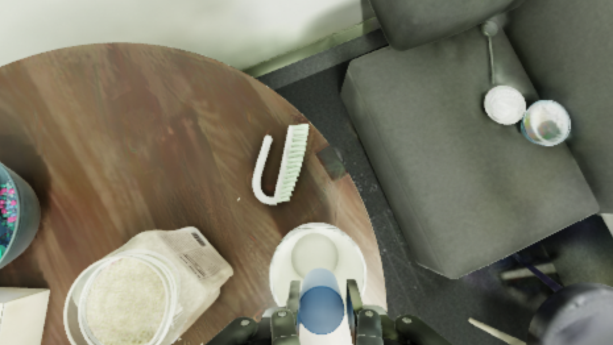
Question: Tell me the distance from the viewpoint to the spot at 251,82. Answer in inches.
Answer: Approx. 17.4 inches

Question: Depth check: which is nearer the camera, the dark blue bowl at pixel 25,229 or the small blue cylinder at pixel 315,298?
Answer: The small blue cylinder

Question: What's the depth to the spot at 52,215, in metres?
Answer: Approx. 0.415 metres

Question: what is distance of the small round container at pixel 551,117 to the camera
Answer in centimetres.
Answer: Approx. 113.3 centimetres

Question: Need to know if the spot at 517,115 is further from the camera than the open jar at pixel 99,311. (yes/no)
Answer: Yes

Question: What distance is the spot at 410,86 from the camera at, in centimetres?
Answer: Approx. 117.9 centimetres

